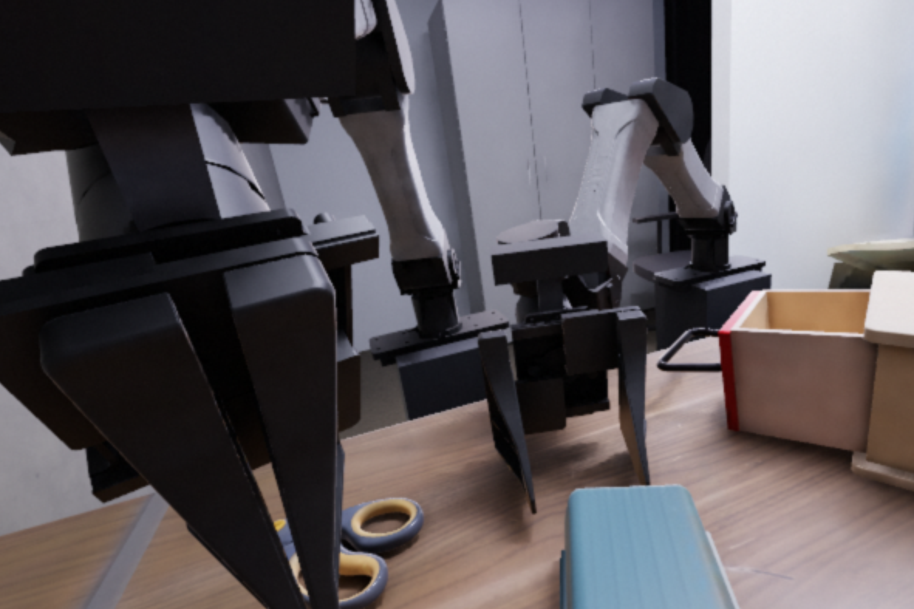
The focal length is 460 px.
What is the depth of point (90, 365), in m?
0.083
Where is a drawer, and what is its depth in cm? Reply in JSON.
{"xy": [812, 364], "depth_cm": 33.7}
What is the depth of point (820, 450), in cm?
35.5
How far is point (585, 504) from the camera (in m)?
0.264
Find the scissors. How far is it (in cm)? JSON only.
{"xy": [350, 563], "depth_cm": 28.6}
